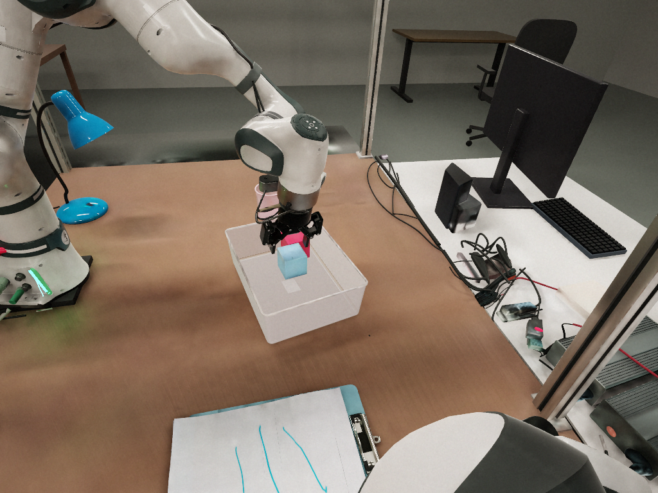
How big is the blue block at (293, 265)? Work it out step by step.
Physical span ≈ 8.3 cm
Opposite edges: (288, 245), (296, 276)
Span in the image = √((296 − 288)² + (276 − 245)²) = 32 px
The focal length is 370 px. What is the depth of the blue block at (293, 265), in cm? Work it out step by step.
Depth = focal length × physical span ÷ span in the image = 370 × 8.3 ÷ 32 = 96.0 cm
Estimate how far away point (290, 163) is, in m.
0.695
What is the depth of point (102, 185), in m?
1.303
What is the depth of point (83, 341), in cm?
78.1
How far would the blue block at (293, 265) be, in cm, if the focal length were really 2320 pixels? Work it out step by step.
Depth = focal length × physical span ÷ span in the image = 2320 × 8.3 ÷ 32 = 601.8 cm
